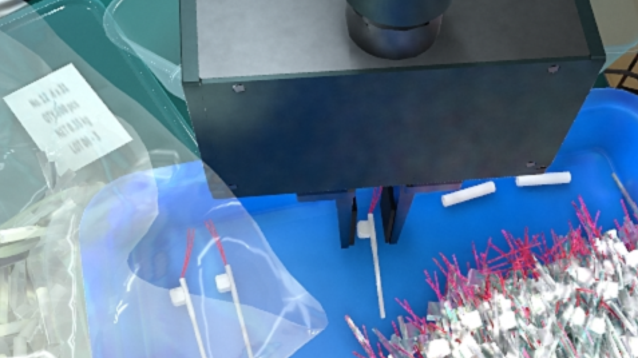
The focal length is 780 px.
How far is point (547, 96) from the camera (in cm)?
29.7
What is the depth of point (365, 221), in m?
0.432
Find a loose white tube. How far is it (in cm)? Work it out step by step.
Position in the image: (460, 197)
Edges: (442, 201), (494, 185)
Size in pixels = √((494 − 442)² + (201 − 185)²) = 54 px
Real size ≈ 3.1 cm
Depth = focal length × real size / size in pixels = 780 × 3.1 / 54 = 44.8 cm
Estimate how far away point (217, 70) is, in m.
0.266
